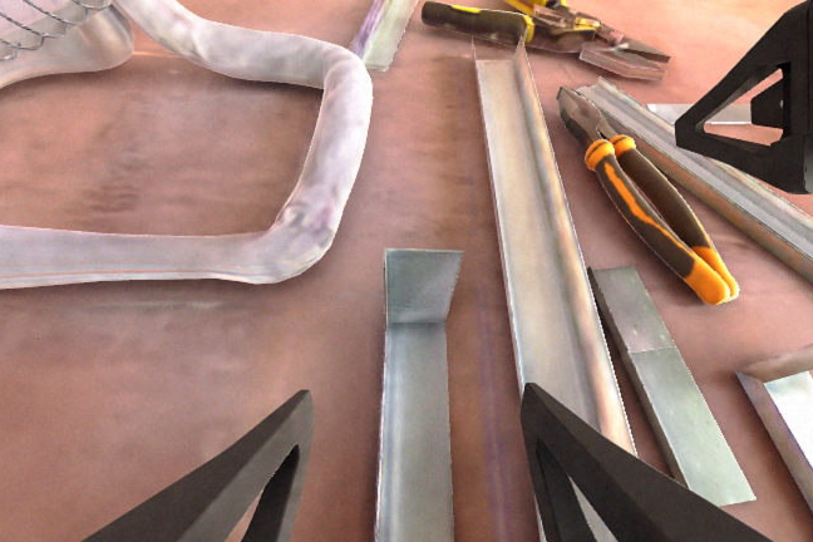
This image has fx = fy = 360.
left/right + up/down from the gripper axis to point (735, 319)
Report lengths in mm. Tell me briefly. Move 194 mm to the right and 38 mm down.
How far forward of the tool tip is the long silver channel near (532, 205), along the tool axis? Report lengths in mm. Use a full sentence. In the gripper's forward direction, the gap from the tips to the long silver channel near (532, 205) measures 179 mm.
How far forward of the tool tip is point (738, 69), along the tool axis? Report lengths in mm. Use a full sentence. In the gripper's forward direction, the gap from the tips to point (738, 69) measures 97 mm.
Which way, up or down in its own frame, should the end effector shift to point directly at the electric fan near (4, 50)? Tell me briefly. Go up.
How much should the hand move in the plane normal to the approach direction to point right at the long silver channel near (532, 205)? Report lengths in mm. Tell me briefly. It's 83 mm to the right and 13 mm up.
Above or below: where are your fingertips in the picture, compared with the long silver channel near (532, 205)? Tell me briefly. The fingertips appear below the long silver channel near (532, 205) in the picture.
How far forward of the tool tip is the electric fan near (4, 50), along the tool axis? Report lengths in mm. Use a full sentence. In the gripper's forward direction, the gap from the tips to the electric fan near (4, 50) measures 110 mm.
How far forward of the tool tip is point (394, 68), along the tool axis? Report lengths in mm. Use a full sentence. In the gripper's forward direction, the gap from the tips to point (394, 68) measures 327 mm.
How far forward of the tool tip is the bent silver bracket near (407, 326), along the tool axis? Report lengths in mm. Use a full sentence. In the gripper's forward direction, the gap from the tips to the bent silver bracket near (407, 326) measures 99 mm.
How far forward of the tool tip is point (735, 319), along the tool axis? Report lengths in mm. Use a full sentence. In the gripper's forward direction, the gap from the tips to point (735, 319) measures 107 mm.
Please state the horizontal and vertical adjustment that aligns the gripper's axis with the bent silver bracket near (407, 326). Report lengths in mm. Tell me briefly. Shift 6 mm to the left and 40 mm down.
